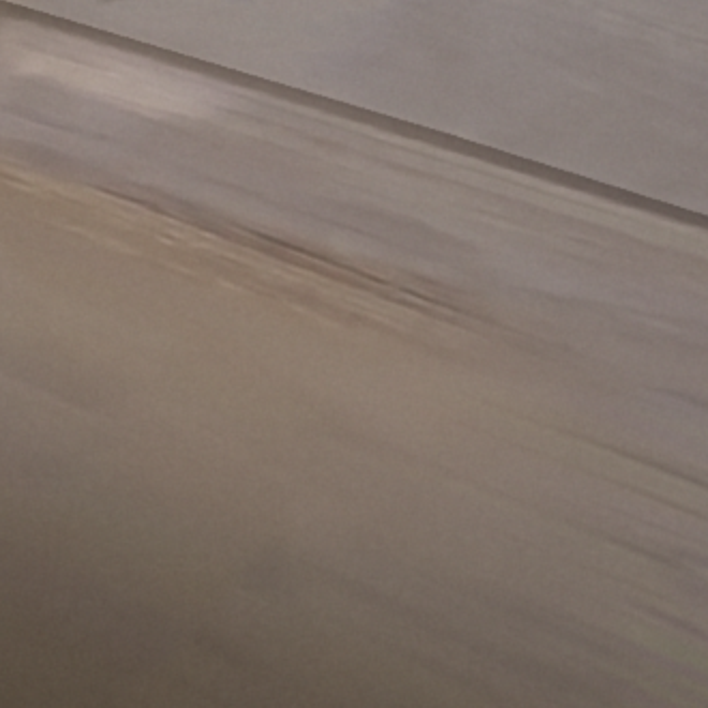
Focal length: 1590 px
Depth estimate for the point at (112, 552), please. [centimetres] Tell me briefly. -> The depth is 13.7 centimetres.
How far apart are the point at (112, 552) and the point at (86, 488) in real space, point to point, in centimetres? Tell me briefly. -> That's roughly 0.9 centimetres.
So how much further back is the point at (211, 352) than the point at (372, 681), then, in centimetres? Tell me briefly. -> Roughly 3.4 centimetres farther from the camera.
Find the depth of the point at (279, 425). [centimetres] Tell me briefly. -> The camera is 15.3 centimetres from the point at (279, 425).
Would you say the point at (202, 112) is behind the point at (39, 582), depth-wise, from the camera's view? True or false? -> true
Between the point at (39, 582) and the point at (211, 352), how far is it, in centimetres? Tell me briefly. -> Close to 3.6 centimetres.
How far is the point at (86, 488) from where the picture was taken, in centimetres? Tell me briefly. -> 14.3 centimetres, roughly.
